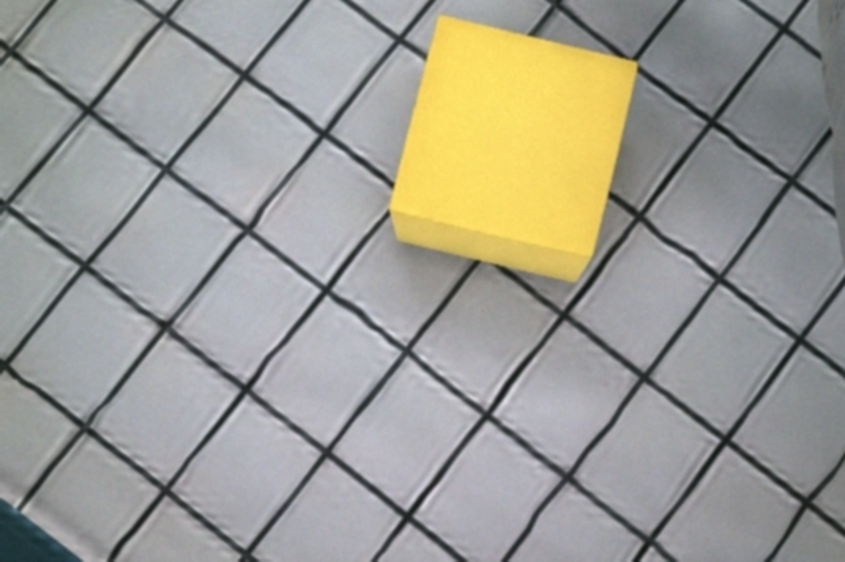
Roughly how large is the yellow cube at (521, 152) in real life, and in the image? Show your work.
Actual size: about 7.1 cm
Opposite edges: (409, 125), (612, 174)
Size in the image = sqrt((612 - 409)^2 + (174 - 125)^2) = 209 px
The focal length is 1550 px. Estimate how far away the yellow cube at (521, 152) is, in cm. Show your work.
Distance from the camera = focal length * actual size / size in the image = 1550 * 7.1 / 209 = 52.7 cm
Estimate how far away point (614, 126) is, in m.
0.53
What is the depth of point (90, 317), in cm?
57.8
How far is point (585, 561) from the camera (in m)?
0.57
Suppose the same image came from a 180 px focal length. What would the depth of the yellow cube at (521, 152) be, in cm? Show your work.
Distance from the camera = focal length * actual size / size in the image = 180 * 7.1 / 209 = 6.1 cm
